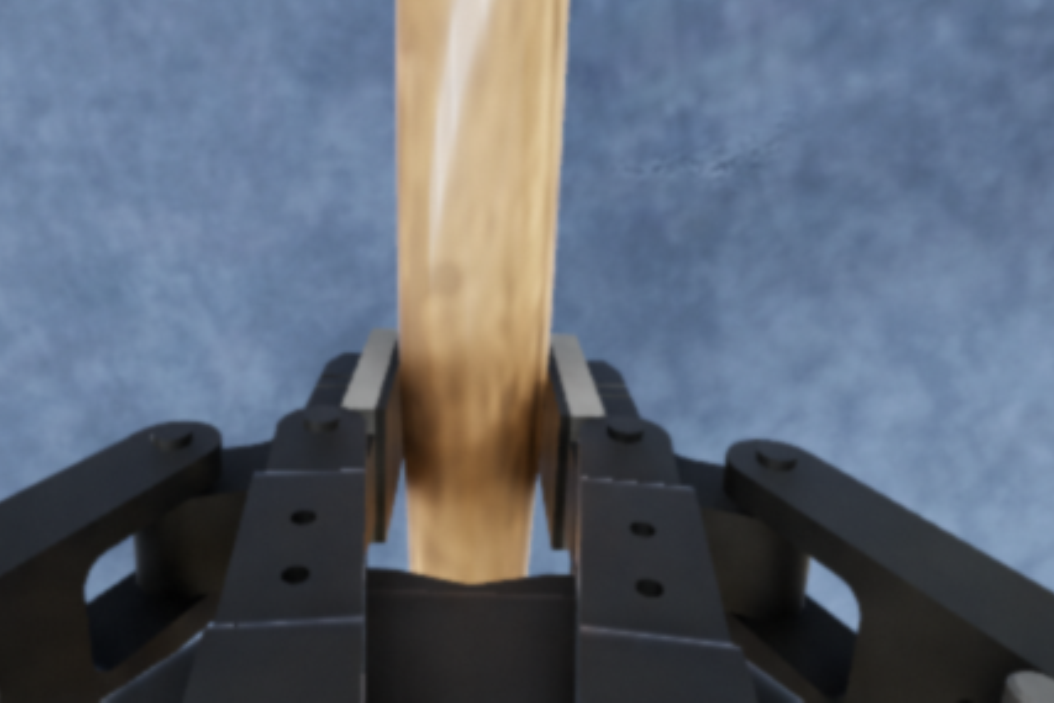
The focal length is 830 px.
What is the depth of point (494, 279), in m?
0.124
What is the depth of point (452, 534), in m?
0.136
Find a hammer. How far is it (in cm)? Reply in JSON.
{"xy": [457, 403], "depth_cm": 12.9}
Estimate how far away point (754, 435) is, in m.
0.219
